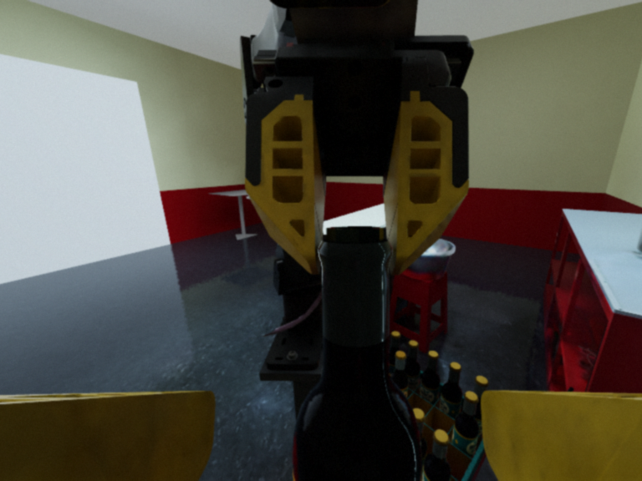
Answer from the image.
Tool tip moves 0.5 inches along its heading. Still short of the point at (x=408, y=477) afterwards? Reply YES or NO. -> YES
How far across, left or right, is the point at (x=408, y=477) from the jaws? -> right by 0.8 inches
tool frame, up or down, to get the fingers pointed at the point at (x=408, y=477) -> down
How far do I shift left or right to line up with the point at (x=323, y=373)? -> left by 0.4 inches
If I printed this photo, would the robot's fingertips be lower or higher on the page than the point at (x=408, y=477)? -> higher
